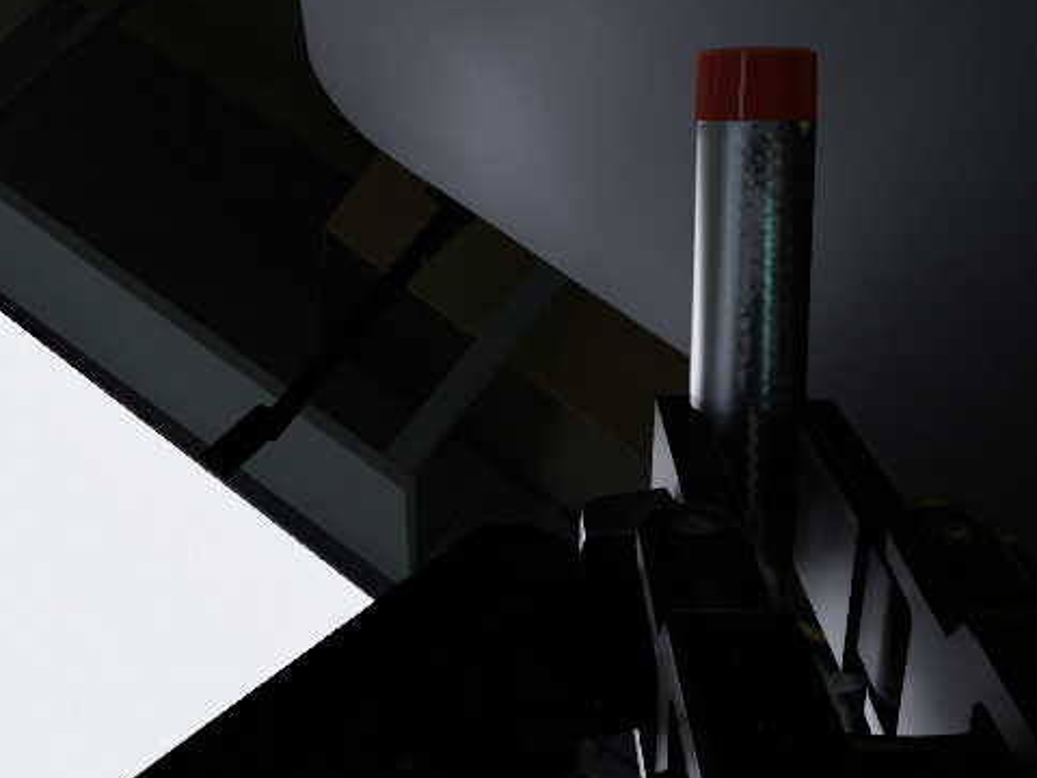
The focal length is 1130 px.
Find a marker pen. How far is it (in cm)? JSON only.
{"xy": [757, 240], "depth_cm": 15.1}
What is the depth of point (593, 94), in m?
0.460
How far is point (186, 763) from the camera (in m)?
0.087
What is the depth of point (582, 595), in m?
0.116
